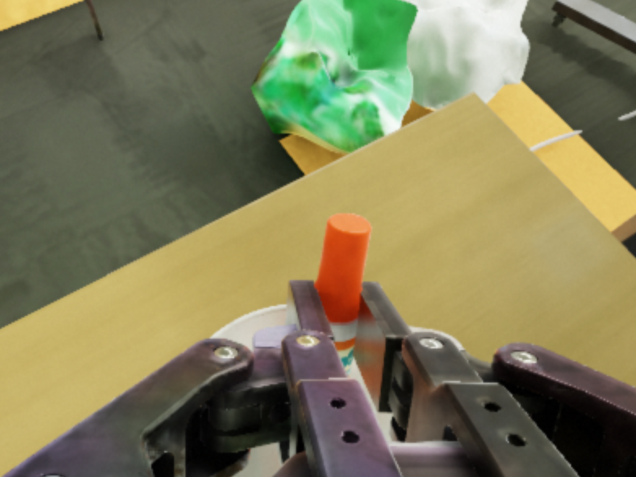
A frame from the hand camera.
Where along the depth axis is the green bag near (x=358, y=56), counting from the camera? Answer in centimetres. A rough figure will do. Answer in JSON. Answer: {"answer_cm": 118}
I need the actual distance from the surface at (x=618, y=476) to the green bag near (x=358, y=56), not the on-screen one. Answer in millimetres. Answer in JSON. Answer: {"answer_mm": 1151}
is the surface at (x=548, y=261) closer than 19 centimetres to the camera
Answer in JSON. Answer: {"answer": false}
